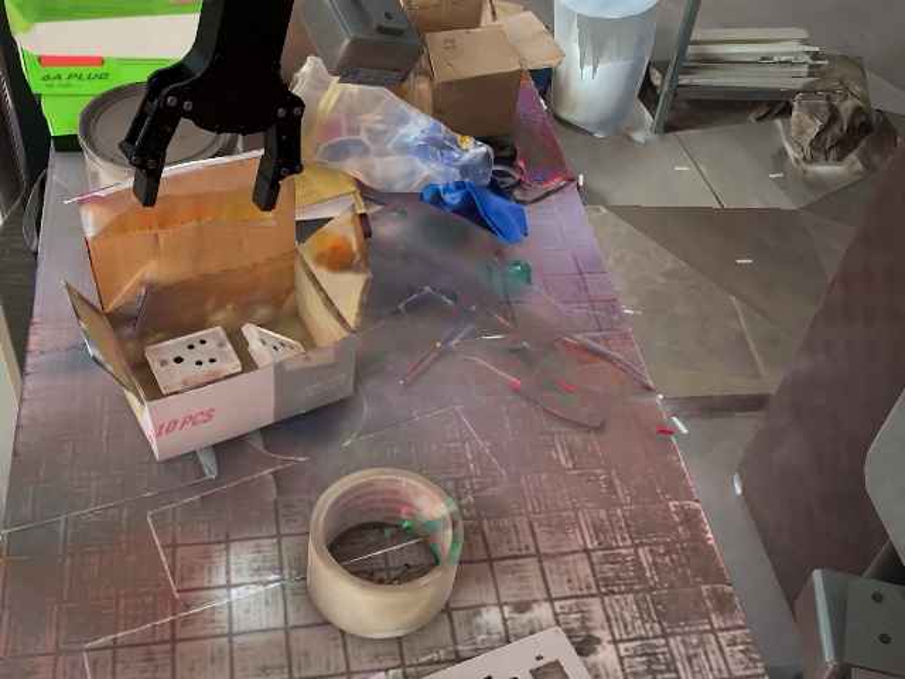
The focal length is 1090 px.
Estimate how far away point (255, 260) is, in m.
0.796
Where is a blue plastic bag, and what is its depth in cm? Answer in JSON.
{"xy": [504, 224], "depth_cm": 87.2}
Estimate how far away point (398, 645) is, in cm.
66.4
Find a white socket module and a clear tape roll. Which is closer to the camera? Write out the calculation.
White socket module: pixel (184, 357), depth ≈ 77.5 cm
Clear tape roll: pixel (333, 512), depth ≈ 68.1 cm
Compare the depths: 68.1 < 77.5
Closer: clear tape roll
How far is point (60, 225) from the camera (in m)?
0.893
